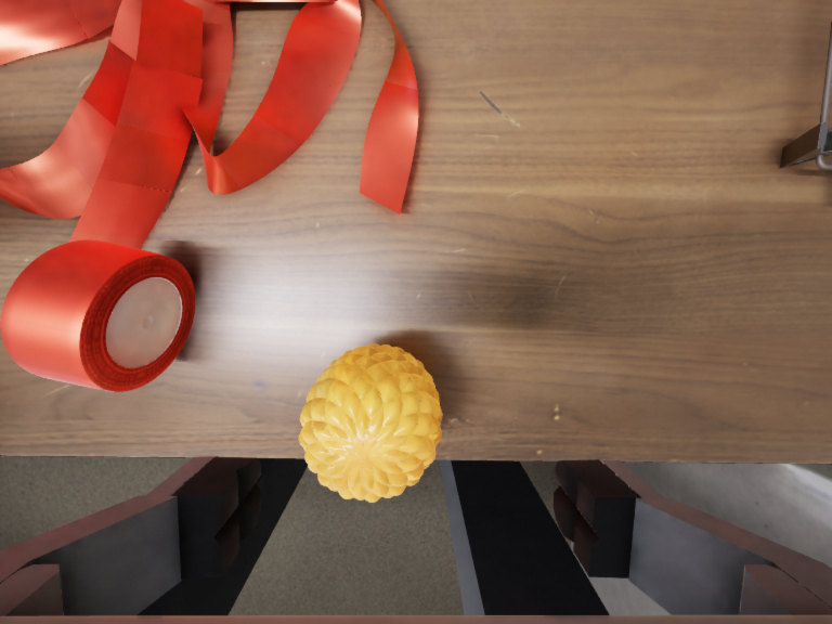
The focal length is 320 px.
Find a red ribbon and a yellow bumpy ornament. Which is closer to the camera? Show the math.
Red ribbon: pixel (178, 48), depth: about 19.9 cm
Yellow bumpy ornament: pixel (365, 392), depth: about 16.9 cm
Compare the depths: 16.9 < 19.9
Closer: yellow bumpy ornament
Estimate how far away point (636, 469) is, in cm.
91.2
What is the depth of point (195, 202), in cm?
24.2
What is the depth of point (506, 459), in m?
0.270
